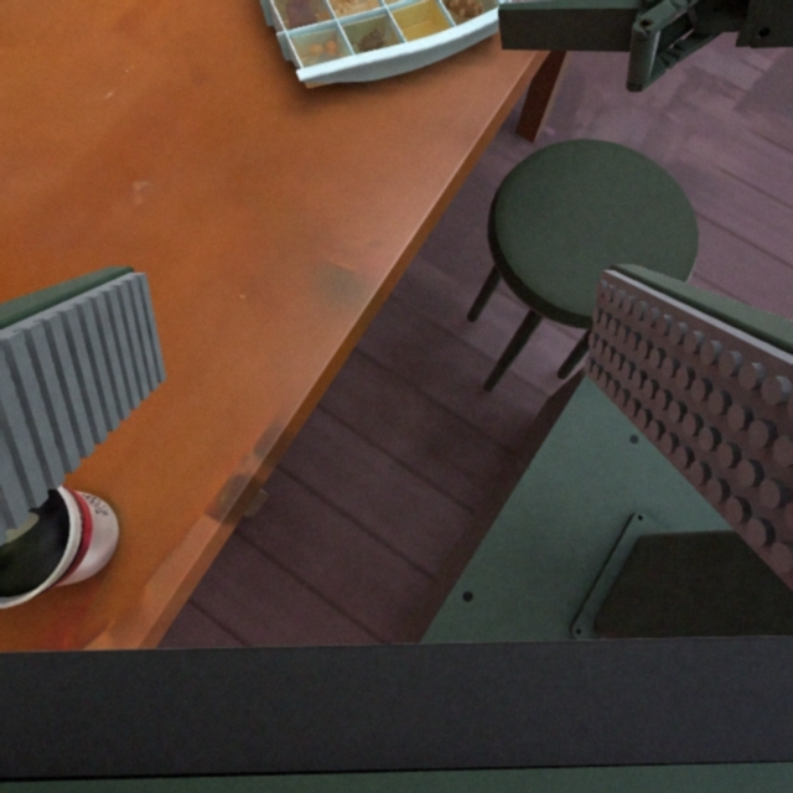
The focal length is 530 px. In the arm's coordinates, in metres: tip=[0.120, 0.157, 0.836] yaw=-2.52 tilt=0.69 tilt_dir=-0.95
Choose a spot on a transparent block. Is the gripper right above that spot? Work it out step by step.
Transparent block: at (314, 52)
Going straight down, the gripper lands at: (385, 515)
Gap right in the picture: about -0.040 m
Gap up in the picture: about 0.248 m
Picture right, in the arm's axes = (cos(yaw), sin(yaw)) = (cos(-2.52), sin(-2.52)) = (-0.813, -0.582)
Picture up, in the arm's axes = (-sin(yaw), cos(yaw)) = (0.582, -0.813)
Move = gap right * picture right + gap up * picture up = -0.040 * (-0.813, -0.582) + 0.248 * (0.582, -0.813) = (0.177, -0.178) m
Target = tip + move = (0.120, 0.157) + (0.177, -0.178) = (0.297, -0.021) m
Distance to move = sqrt(0.177^2 + (-0.178)^2) = 0.251 m
Lined up (within 0.02 m)? 0.251 >= 0.02, so no
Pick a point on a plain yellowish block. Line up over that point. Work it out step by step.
Plain yellowish block: at (410, 16)
Going straight down, the gripper lands at: (385, 515)
Gap right in the picture: about 0.022 m
Gap up in the picture: about 0.277 m
Picture right, in the arm's axes = (cos(yaw), sin(yaw)) = (cos(-2.52), sin(-2.52)) = (-0.813, -0.582)
Picture up, in the arm's axes = (-sin(yaw), cos(yaw)) = (0.582, -0.813)
Move = gap right * picture right + gap up * picture up = 0.022 * (-0.813, -0.582) + 0.277 * (0.582, -0.813) = (0.143, -0.238) m
Target = tip + move = (0.120, 0.157) + (0.143, -0.238) = (0.263, -0.081) m
Distance to move = sqrt(0.143^2 + (-0.238)^2) = 0.278 m
Lined up to begin with (within 0.02 m)? 0.278 >= 0.02, so no
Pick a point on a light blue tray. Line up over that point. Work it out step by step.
Light blue tray: at (466, 35)
Going straight down, the gripper lands at: (385, 515)
Gap right in the picture: about 0.056 m
Gap up in the picture: about 0.261 m
Picture right, in the arm's axes = (cos(yaw), sin(yaw)) = (cos(-2.52), sin(-2.52)) = (-0.813, -0.582)
Picture up, in the arm's axes = (-sin(yaw), cos(yaw)) = (0.582, -0.813)
Move = gap right * picture right + gap up * picture up = 0.056 * (-0.813, -0.582) + 0.261 * (0.582, -0.813) = (0.106, -0.245) m
Target = tip + move = (0.120, 0.157) + (0.106, -0.245) = (0.226, -0.088) m
Distance to move = sqrt(0.106^2 + (-0.245)^2) = 0.267 m
Lined up to begin with (within 0.02 m)? 0.267 >= 0.02, so no
